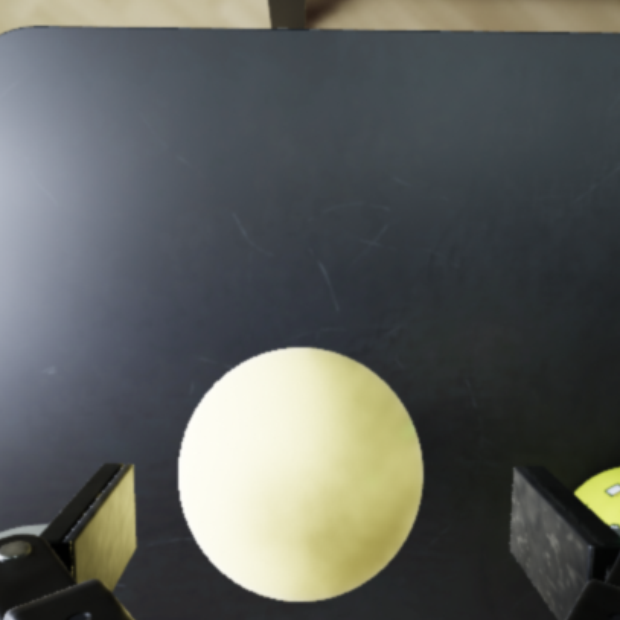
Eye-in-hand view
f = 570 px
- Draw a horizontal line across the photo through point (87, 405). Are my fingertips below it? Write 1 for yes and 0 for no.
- 1.
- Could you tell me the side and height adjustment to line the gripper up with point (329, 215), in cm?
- 1.0 cm to the right, 7.5 cm up.
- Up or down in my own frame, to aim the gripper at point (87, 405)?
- Down.
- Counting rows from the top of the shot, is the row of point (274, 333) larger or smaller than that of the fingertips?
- Smaller.
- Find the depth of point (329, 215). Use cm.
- 31.3 cm.
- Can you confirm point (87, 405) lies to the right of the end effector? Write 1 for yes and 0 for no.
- 0
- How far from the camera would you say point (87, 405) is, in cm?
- 32.3 cm.
